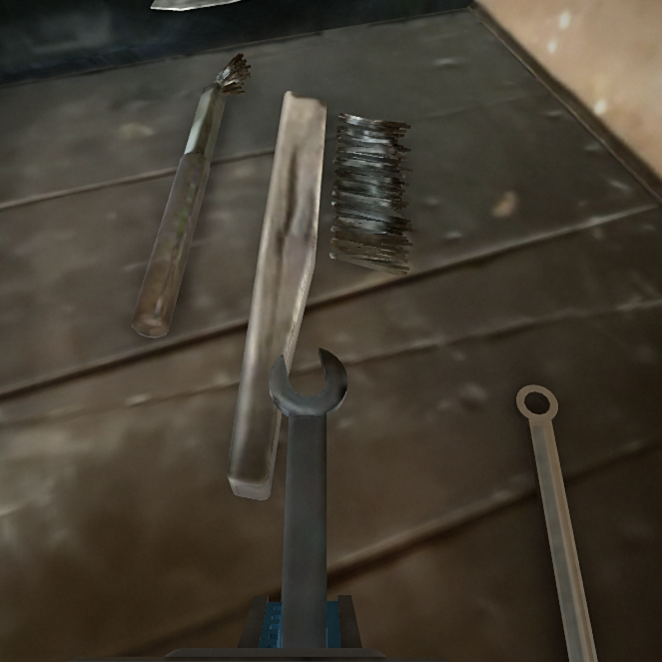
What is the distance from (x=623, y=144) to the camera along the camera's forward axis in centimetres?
30.7

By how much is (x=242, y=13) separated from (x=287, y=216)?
0.171 metres

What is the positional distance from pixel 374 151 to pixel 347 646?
0.228 m

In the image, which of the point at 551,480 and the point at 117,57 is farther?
the point at 117,57

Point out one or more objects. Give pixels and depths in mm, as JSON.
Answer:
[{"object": "grey open-end wrench", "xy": [300, 585], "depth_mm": 142}, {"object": "wooden wire brush", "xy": [298, 115], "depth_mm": 280}, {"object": "small round brush", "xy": [175, 257], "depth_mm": 236}]

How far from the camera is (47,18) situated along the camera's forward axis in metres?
0.288

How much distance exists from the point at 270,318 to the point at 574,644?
0.155 metres

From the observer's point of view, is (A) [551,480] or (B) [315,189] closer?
(A) [551,480]

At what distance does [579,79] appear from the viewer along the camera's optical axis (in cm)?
32.3

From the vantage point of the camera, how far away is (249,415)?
18.7cm

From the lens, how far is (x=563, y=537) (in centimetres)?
18.9

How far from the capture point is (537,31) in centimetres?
34.2

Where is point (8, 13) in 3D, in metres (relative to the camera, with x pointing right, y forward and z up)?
(-0.174, 0.280, 0.172)

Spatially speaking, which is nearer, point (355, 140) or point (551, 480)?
point (551, 480)

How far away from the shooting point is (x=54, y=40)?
0.298m

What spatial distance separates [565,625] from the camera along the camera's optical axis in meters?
0.175

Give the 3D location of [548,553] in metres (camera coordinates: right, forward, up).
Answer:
(0.078, 0.189, -0.080)

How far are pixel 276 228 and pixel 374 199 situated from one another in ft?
0.171
